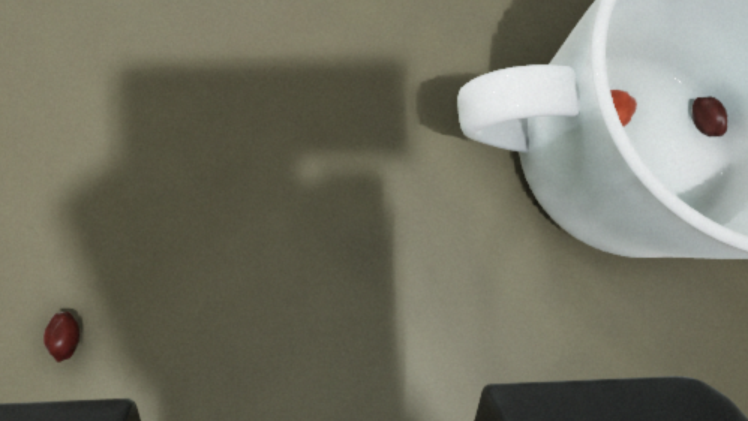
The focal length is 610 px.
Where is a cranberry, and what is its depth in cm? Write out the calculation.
Location: (62, 333)
Opposite edges: (62, 312), (62, 360)
Size in pixels = 360 - 312 = 48 px
True size ≈ 1.5 cm
Distance from the camera = focal length * true size / size in pixels = 610 * 1.5 / 48 = 19.1 cm
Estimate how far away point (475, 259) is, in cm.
20.9
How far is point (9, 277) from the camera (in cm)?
20.5
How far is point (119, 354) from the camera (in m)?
0.201
